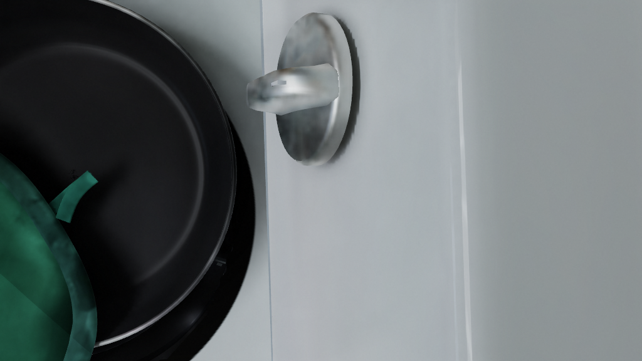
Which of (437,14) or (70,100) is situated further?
(70,100)

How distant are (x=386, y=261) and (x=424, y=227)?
0.021 m

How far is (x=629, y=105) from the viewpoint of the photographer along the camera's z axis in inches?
4.78

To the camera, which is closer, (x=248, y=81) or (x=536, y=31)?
(x=536, y=31)

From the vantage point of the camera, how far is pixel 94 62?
33.9 cm

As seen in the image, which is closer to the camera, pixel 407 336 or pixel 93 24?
pixel 407 336

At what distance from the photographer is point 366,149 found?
0.511 ft

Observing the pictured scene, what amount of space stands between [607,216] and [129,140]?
0.288 metres

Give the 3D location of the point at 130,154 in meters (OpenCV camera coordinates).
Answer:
(-0.119, -0.016, 0.340)

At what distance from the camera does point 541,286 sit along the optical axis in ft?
0.394

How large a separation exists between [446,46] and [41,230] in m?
0.273

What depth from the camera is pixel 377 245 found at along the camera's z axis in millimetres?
151

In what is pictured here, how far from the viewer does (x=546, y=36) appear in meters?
0.121

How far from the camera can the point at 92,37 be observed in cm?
33.5

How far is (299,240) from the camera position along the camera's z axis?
0.665 feet

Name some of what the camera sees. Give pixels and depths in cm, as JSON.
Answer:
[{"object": "stove knob", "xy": [318, 42], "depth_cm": 16.2}]

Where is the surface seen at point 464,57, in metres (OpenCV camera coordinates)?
(0.032, -0.027, 0.121)

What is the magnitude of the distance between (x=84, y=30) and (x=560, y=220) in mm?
306
